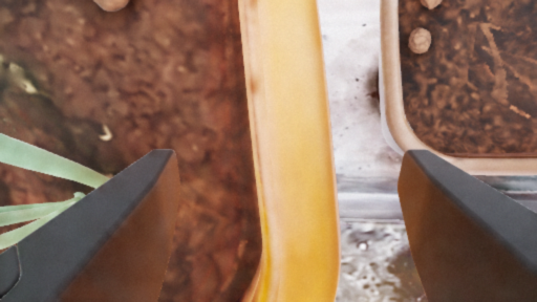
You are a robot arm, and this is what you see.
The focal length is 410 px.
Centering the tool tip on the point at [59, 47] calls for a sideways translation of 74 mm to the left.
The point at [59, 47] lies ahead of the gripper tips, along the gripper axis, by 66 mm.
Taken left-right from the claw, the point at [170, 143] is located 40 mm to the left.
The point at [473, 146] is located 339 mm from the end effector's fingertips.
Looking down the gripper's axis, the fingertips are behind the point at [170, 143] by 59 mm.
